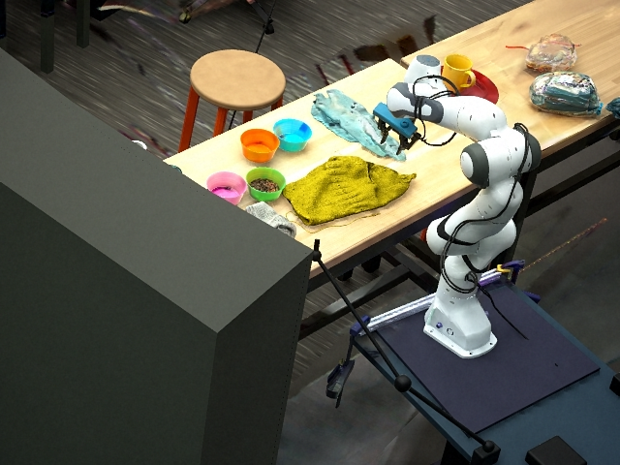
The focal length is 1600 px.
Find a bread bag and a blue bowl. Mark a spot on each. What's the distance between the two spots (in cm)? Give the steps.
Bread bag: at (578, 92), depth ≈ 511.5 cm
Blue bowl: at (290, 133), depth ≈ 488.7 cm
Gap across the image ≈ 92.9 cm
Depth gap = 511.5 - 488.7 = 22.8 cm
Straight-line distance = √(gap across the image² + depth gap²) = √(92.9² + 22.8²) = 95.7 cm
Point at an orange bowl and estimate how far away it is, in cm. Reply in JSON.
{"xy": [255, 152], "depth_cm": 472.0}
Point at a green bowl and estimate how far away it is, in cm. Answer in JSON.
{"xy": [259, 195], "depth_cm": 460.2}
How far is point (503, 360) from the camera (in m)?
4.55
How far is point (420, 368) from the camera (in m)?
4.48
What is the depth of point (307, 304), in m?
5.73
